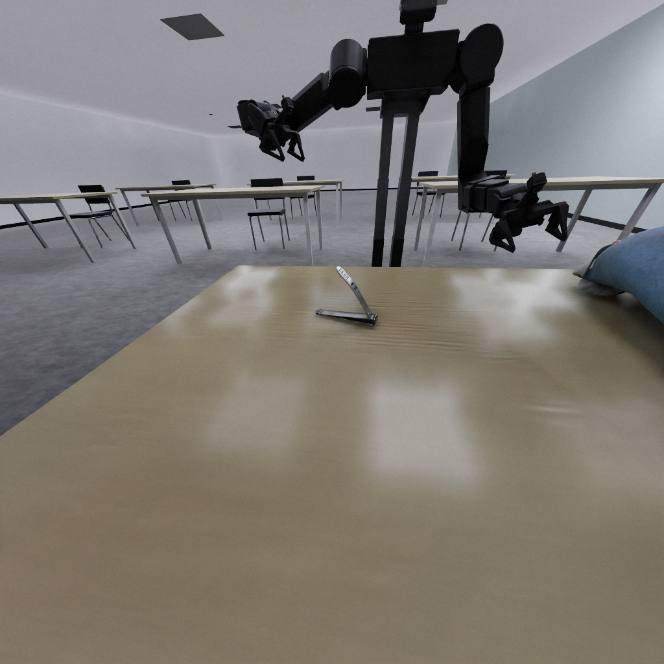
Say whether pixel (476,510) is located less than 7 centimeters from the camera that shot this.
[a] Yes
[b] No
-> [b] No
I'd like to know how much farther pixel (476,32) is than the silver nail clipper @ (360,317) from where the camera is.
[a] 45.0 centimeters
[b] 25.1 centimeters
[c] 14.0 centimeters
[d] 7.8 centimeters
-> [a] 45.0 centimeters
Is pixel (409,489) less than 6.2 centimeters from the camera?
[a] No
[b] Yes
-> [a] No
